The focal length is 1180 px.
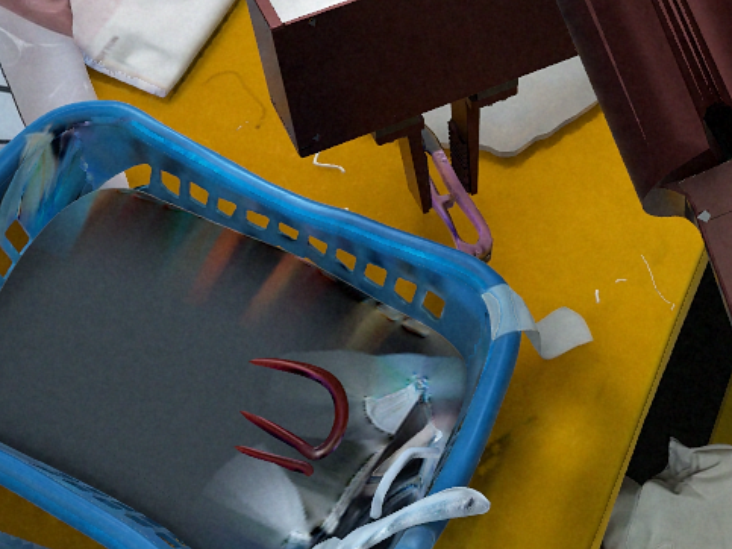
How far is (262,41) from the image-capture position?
550 millimetres

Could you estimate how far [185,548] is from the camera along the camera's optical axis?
1.954ft

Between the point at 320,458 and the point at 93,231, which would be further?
the point at 93,231

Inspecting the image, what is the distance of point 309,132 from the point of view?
568 mm

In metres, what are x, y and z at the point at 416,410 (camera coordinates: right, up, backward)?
(0.026, -0.070, -0.608)

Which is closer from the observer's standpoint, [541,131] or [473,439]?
[473,439]

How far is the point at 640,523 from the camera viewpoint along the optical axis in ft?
2.79

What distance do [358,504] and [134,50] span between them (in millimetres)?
352

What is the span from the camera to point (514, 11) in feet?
1.84

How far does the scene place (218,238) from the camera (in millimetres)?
653

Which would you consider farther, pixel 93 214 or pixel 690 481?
pixel 690 481

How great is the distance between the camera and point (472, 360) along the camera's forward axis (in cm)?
62.2

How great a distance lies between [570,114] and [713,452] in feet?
1.00

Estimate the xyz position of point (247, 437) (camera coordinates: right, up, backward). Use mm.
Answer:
(-60, -83, -602)

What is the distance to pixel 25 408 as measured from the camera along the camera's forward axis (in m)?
0.61

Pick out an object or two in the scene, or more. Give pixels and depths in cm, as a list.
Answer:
- dark grey rectangular panel [185,302]: 63.8 cm
- white cable [406,458]: 55.7 cm
- red handled scissors [315,375]: 61.5 cm
- small pink thread snips [458,191]: 66.4 cm

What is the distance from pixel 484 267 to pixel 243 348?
134mm

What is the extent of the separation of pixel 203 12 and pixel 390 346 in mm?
289
